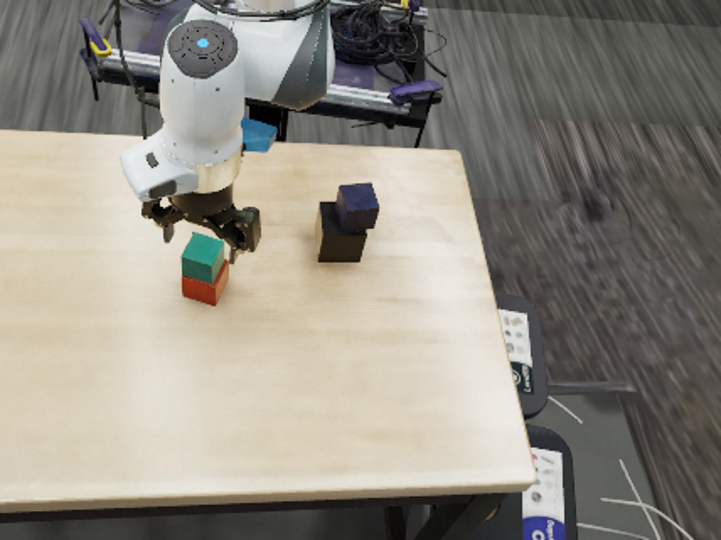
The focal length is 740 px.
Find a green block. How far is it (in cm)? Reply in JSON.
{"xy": [196, 254], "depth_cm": 97.6}
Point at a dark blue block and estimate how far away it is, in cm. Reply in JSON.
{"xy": [349, 211], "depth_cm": 103.7}
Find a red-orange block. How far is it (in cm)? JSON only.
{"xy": [201, 291], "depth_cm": 102.0}
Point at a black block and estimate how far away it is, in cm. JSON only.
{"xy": [342, 249], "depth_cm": 109.7}
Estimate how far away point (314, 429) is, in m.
0.950
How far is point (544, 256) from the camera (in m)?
2.497
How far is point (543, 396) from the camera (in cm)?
156.8
